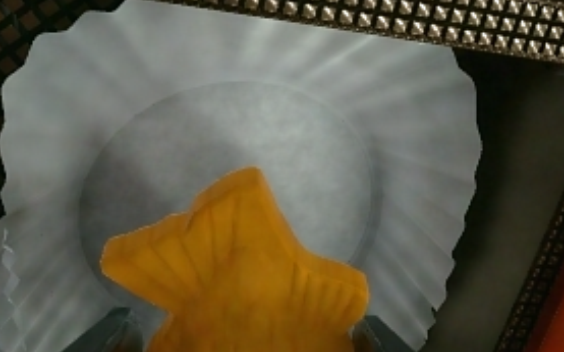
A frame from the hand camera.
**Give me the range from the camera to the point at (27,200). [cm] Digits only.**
14.5

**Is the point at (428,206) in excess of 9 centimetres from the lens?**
Yep.

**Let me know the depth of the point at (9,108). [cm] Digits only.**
13.8

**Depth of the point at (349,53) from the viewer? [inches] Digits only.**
5.9

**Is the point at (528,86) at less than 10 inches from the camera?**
Yep.

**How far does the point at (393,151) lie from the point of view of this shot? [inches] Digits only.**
6.5

